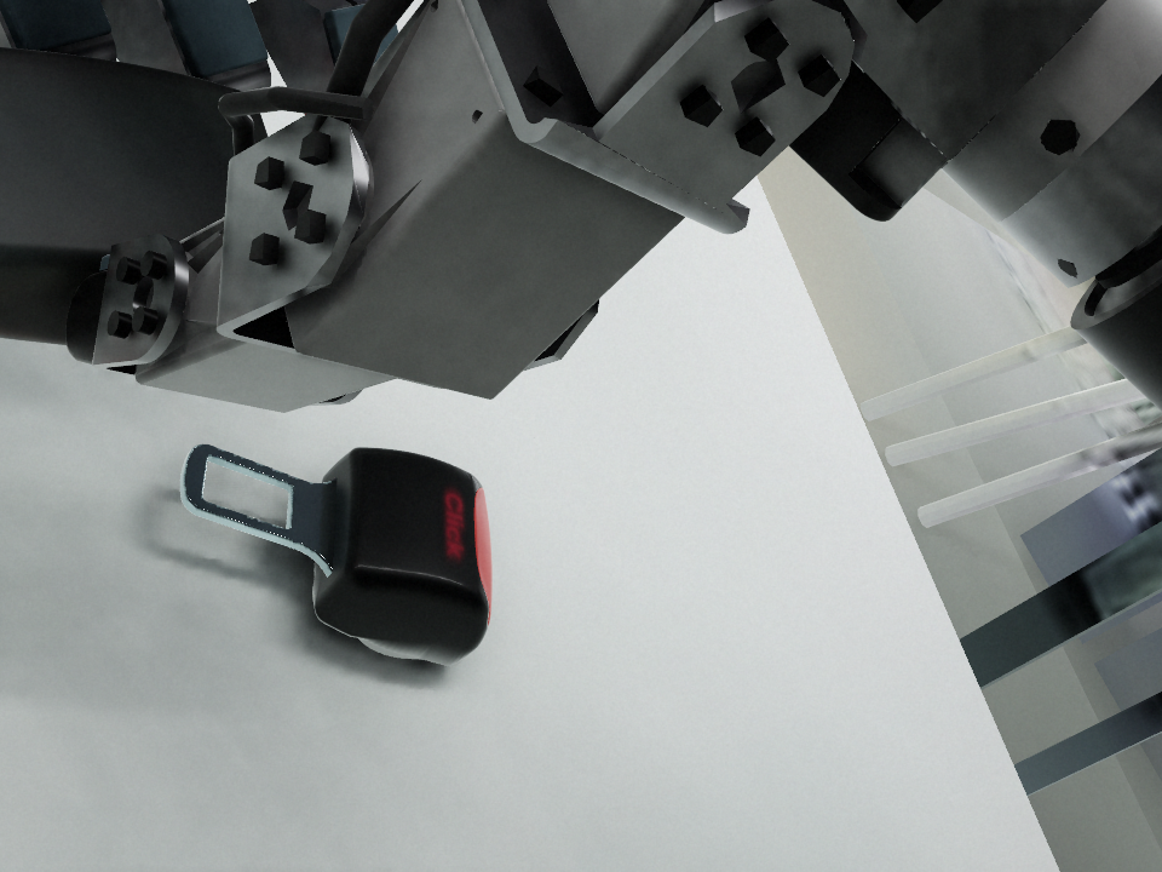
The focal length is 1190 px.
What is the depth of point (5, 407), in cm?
28.6
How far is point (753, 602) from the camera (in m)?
0.452
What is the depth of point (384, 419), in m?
0.373
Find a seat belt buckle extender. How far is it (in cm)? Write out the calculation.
Position in the image: (407, 521)
Edges: (216, 522), (492, 569)
Size in the image = √((492 − 216)² + (569 − 522)²) = 280 px
Physical size ≈ 7.3 cm
Distance = focal length × physical size / size in the image = 1190 × 7.3 / 280 = 31.0 cm
